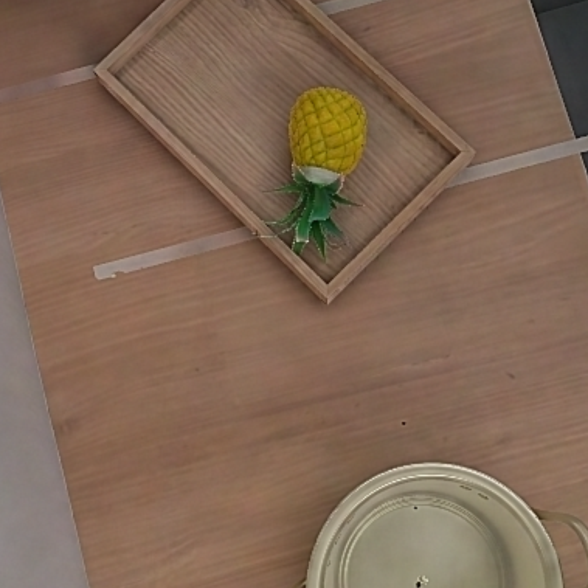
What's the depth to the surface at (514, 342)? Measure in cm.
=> roughly 70.4 cm
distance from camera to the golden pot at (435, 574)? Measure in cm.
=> roughly 66.8 cm
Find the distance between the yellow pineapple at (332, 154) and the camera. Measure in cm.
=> roughly 67.4 cm
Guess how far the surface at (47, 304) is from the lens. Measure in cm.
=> roughly 71.5 cm
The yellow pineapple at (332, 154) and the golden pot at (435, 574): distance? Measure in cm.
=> roughly 31.3 cm
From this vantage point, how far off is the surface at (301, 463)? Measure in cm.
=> roughly 68.8 cm
